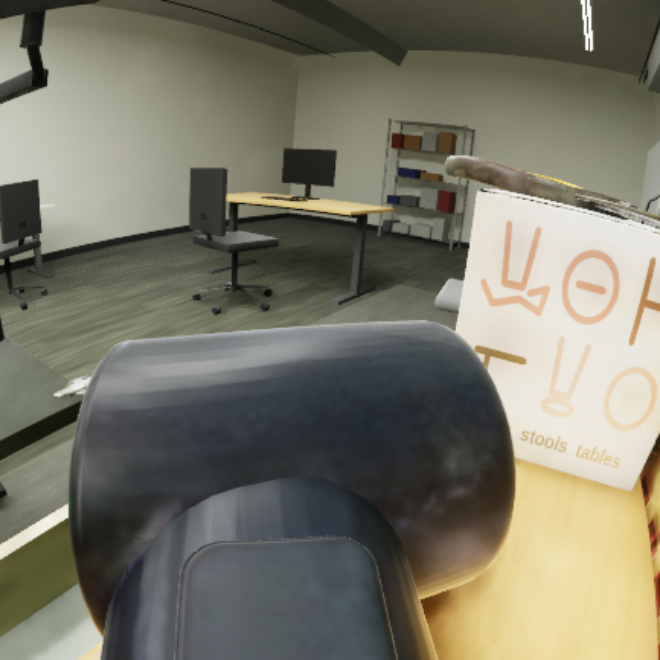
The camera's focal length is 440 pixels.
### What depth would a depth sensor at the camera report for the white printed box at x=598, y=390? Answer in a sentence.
I'd estimate 12.9 cm.

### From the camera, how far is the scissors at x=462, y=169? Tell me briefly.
Roughly 19.0 cm.

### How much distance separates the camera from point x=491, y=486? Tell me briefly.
7.0 cm from the camera.

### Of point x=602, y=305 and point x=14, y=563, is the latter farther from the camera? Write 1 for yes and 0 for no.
1

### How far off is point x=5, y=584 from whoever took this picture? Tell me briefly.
Estimated at 24.4 cm.

